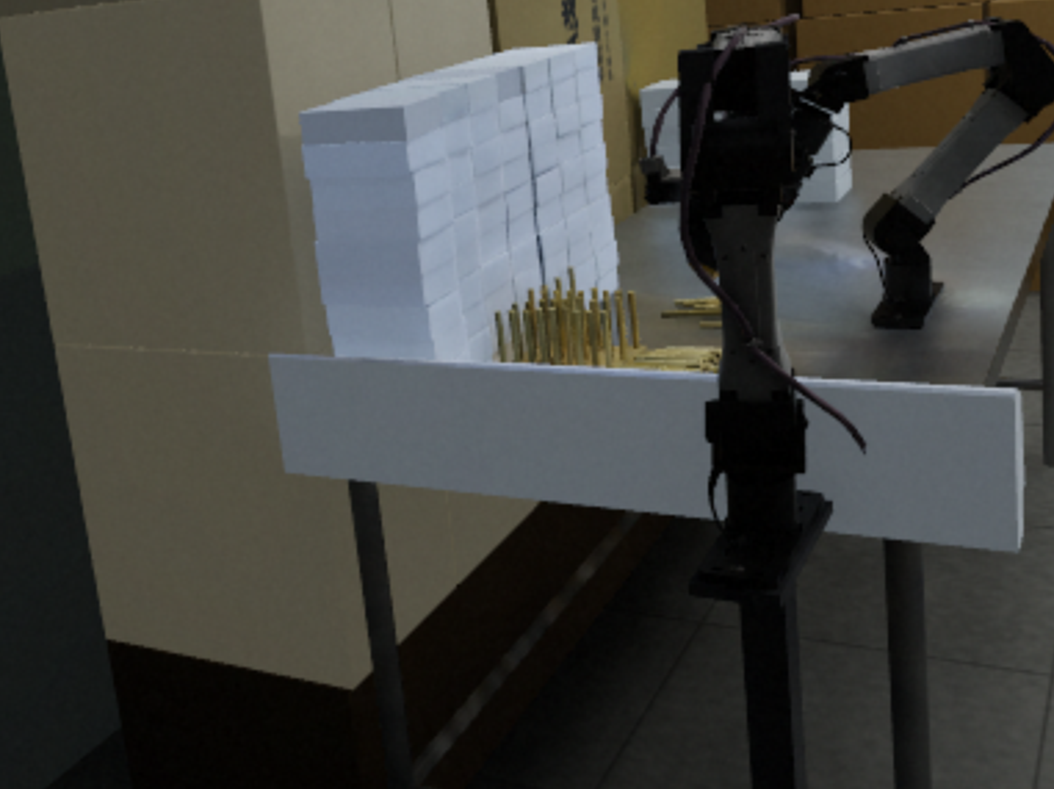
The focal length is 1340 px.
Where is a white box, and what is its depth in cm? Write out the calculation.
Location: (380, 195)
Endpoints: (312, 198), (450, 181)
Apparent size = √((450 − 312)² + (198 − 181)²) = 139 px
Real size ≈ 17.2 cm
Distance = focal length × real size ÷ apparent size = 1340 × 17.2 ÷ 139 = 165.8 cm
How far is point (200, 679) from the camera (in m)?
2.022
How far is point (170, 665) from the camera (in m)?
2.050
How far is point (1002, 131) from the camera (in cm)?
182.3
